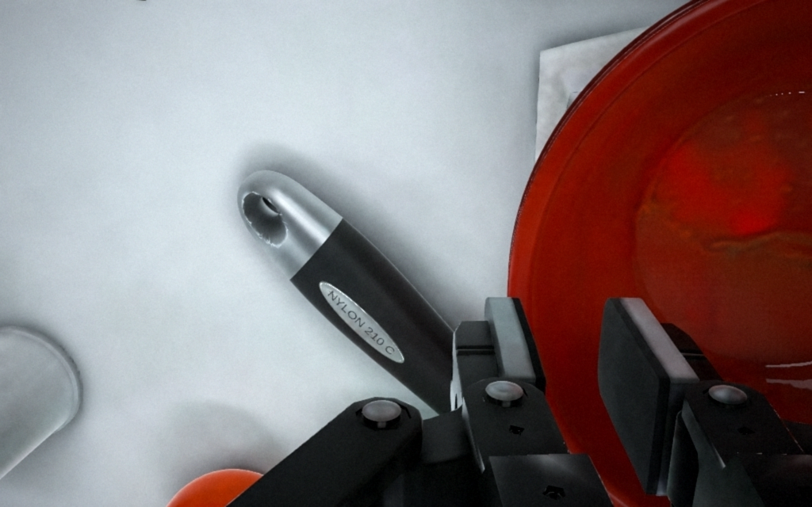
Query: Along the approach axis only, how far from the fingertips to the black serving spoon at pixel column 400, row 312 in inches? Round it. Spell it out.
Result: Four inches.
Query: Sideways distance, fingertips to point column 627, row 104 in inches? Round it. Spell it out.
Result: One inch right.
Query: How far must the arm move sideways so the gripper is aligned with point column 753, row 24 in inches? Round it. Spell it out.
Result: Two inches right.
Query: For alignment with point column 753, row 24, how much vertical motion in the tool frame does the gripper need in inches? Round it. Spell it out.
Result: Two inches up.
Query: in the cam frame, jaws up or down toward point column 627, row 104
Result: Up.
Query: Is the target, point column 392, row 172, left or right of where the fingers are?
Result: Left.
Query: Given the gripper's current pointing direction, how far ahead of the fingertips is point column 627, row 104 in inches? Round it. Spell it out.
Result: Two inches.
